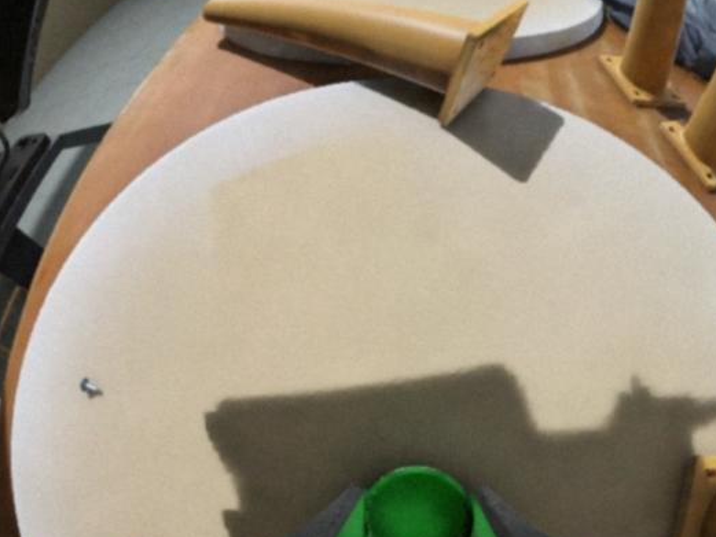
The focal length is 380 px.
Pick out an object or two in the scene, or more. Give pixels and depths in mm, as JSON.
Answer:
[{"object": "green bottle cap", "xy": [437, 528], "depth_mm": 98}, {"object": "yellow leg", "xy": [656, 37], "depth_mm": 165}]

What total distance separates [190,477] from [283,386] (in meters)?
0.056

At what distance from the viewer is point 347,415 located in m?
0.132

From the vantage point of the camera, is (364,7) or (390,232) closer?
(390,232)

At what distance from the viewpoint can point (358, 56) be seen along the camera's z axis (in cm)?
20.1

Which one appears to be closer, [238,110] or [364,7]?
[364,7]

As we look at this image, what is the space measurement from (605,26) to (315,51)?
0.910 feet

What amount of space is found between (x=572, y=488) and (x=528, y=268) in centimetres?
9.1

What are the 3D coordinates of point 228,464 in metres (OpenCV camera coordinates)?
(-0.052, 0.074, 0.129)

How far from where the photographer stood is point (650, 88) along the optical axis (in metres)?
0.200

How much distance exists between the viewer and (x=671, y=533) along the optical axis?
8.6cm

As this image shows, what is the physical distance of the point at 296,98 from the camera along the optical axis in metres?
0.216

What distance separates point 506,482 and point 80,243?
0.825 feet

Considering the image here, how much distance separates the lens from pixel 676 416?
107 mm

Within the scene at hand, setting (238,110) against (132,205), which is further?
(238,110)

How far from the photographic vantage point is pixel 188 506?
12.2 cm

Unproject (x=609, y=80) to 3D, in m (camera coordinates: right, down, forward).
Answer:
(0.186, -0.147, 0.221)

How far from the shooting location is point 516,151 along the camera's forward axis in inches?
6.93
